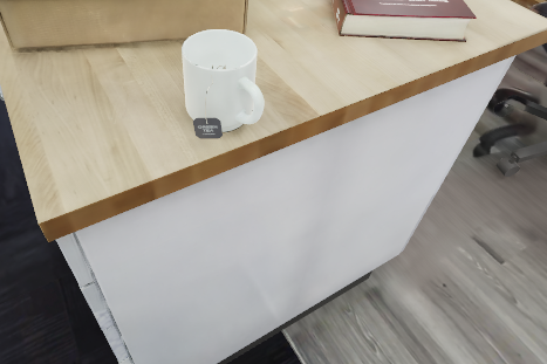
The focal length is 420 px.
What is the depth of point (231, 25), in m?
0.61
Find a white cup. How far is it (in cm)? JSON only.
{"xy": [237, 87], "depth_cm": 43.1}
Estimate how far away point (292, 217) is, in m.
0.71
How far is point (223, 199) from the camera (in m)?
0.57
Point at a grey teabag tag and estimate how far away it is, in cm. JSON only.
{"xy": [211, 126], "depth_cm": 42.8}
